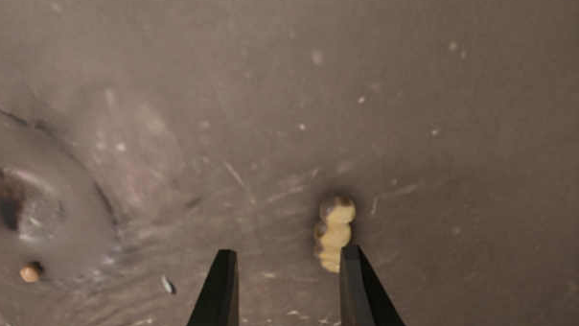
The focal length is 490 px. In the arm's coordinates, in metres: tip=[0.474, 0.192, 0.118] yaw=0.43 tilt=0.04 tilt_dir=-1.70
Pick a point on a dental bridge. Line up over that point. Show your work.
Dental bridge: pixel (327, 245)
Spot straight below the gripper: (289, 165)
Offset right in the picture ≈ 0.015 m
Offset up in the picture ≈ -0.031 m
Picture right, in the arm's axes = (cos(yaw), sin(yaw)) = (cos(0.43), sin(0.43)) = (0.909, 0.417)
Picture up, in the arm's axes = (-sin(yaw), cos(yaw)) = (-0.417, 0.909)
Move = offset right · picture right + offset up · picture up = 0.015 · (0.909, 0.417) + (-0.031) · (-0.417, 0.909) = (0.027, -0.022) m
New position = tip + move = (0.474, 0.192) + (0.027, -0.022) = (0.501, 0.170) m
Distance to move = √(0.027² + (-0.022)²) = 0.035 m
Lined up before moving (within 0.02 m)? 0.035 ≥ 0.02, so no
